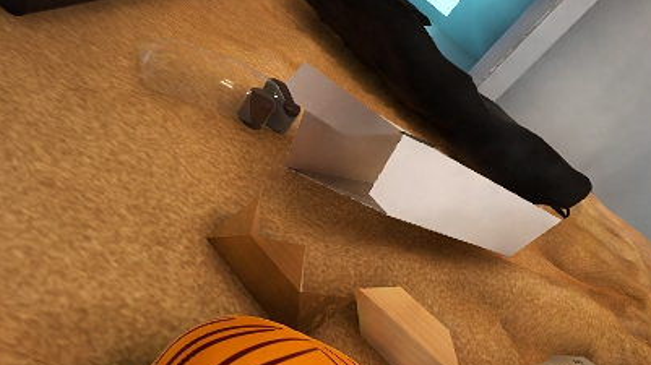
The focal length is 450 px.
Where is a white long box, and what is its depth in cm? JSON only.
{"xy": [361, 138], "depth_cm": 25.8}
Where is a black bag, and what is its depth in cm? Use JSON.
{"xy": [426, 81], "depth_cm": 39.2}
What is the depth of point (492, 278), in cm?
29.0
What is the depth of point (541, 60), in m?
1.625
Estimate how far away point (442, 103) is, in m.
0.399
